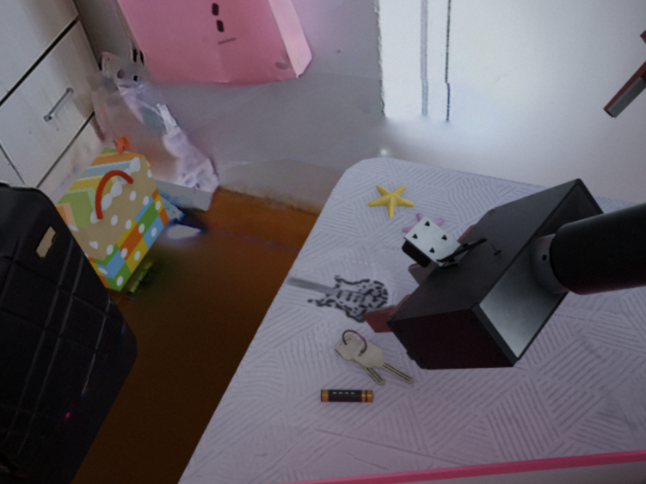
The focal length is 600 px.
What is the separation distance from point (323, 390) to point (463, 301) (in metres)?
0.19

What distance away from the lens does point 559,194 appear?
40.5cm

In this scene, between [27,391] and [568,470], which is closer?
[568,470]

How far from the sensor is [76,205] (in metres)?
1.22

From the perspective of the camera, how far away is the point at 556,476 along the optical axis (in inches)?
14.92

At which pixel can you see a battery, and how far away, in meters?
[342,396], 0.502 meters

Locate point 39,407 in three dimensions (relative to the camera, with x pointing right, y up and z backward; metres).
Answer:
(-0.433, -0.253, -0.922)

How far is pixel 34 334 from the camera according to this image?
895 millimetres

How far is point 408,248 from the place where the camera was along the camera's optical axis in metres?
0.45

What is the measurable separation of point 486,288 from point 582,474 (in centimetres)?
13.9

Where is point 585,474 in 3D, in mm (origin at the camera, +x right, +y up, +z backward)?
(165, -146, -379)

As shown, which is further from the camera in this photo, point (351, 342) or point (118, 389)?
point (118, 389)

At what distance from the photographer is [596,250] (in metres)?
0.32

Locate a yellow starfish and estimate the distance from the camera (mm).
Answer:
[385,199], 651 mm

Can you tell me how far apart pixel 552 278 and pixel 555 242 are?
2.3 centimetres

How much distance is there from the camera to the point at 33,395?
904 mm

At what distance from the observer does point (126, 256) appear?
1330 mm

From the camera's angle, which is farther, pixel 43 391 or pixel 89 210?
pixel 89 210

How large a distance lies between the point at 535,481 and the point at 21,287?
2.434ft
